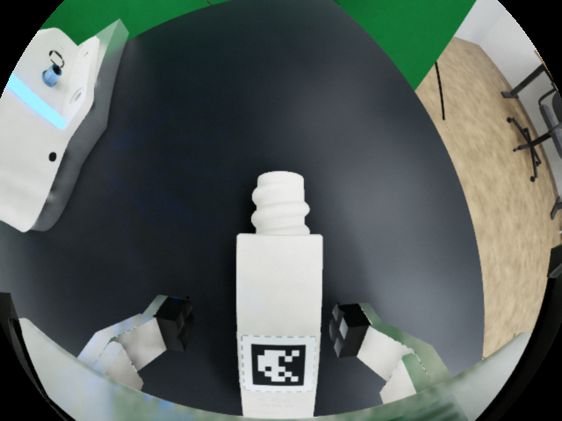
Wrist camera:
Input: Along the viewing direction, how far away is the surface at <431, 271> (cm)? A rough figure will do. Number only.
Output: 10
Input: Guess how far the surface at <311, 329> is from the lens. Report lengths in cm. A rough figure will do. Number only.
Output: 6
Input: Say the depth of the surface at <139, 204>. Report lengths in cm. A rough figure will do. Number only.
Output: 11
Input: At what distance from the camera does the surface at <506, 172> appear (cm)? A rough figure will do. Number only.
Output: 88
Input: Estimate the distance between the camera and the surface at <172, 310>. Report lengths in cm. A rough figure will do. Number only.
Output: 7
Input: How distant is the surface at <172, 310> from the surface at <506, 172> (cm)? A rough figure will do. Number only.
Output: 194
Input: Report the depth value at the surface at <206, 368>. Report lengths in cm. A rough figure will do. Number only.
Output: 9
